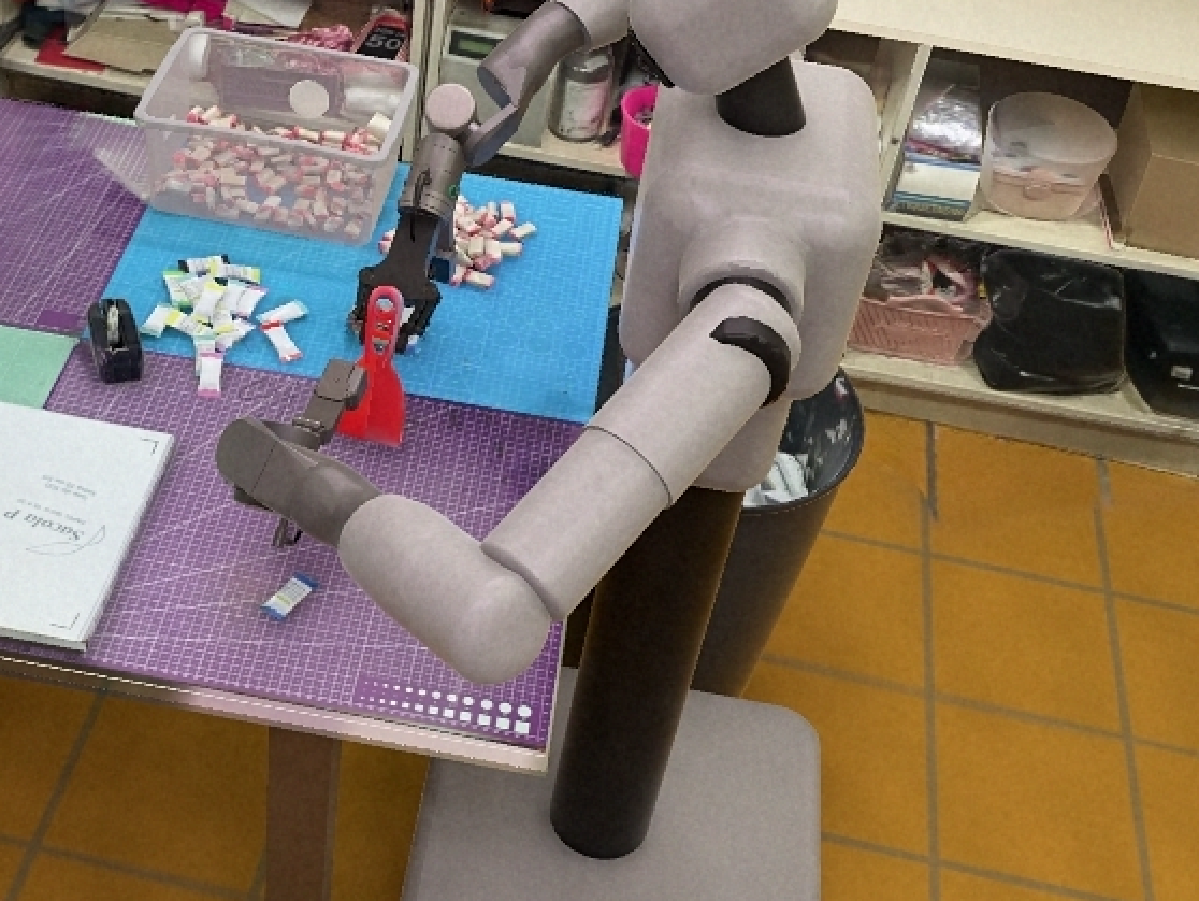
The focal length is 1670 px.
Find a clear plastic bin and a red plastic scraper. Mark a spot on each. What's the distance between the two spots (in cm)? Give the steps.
Clear plastic bin: pixel (319, 201), depth ≈ 205.1 cm
Red plastic scraper: pixel (377, 426), depth ≈ 180.5 cm
Difference across the image ≈ 28.2 cm
Depth difference = 205.1 − 180.5 = 24.6 cm
Total distance = √(difference across the image² + depth difference²) = √(28.2² + 24.6²) = 37.4 cm
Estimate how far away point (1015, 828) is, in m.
2.51
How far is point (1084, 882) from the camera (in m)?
2.46
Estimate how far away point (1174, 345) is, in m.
2.91
